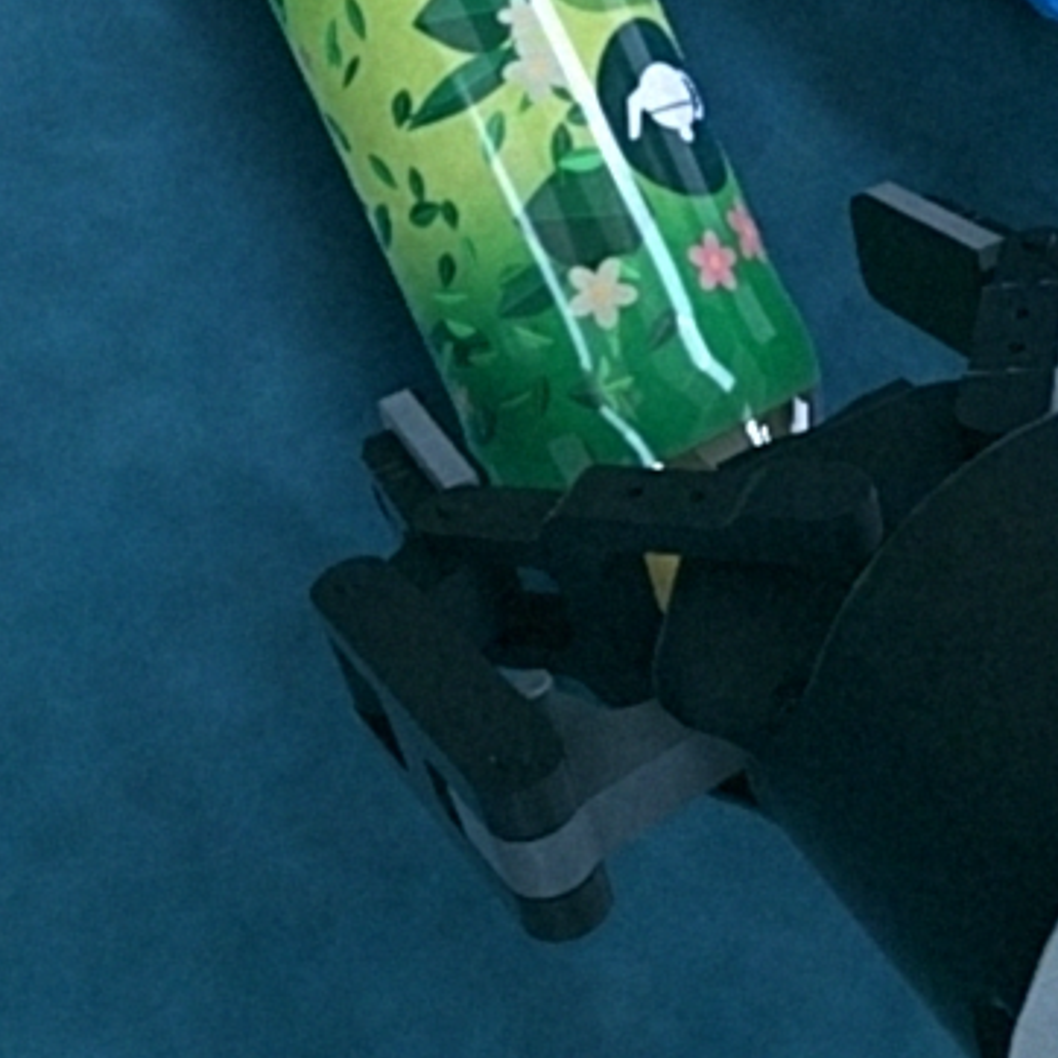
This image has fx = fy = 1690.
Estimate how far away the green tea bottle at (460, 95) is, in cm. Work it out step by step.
True size ≈ 6.2 cm
Edges: (339, 149), (660, 7)
Apparent size = √((660 − 339)² + (149 − 7)²) = 351 px
Depth = focal length × true size ÷ apparent size = 1690 × 6.2 ÷ 351 = 29.9 cm
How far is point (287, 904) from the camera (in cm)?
30.3
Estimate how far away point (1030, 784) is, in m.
0.151
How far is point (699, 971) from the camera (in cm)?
33.3
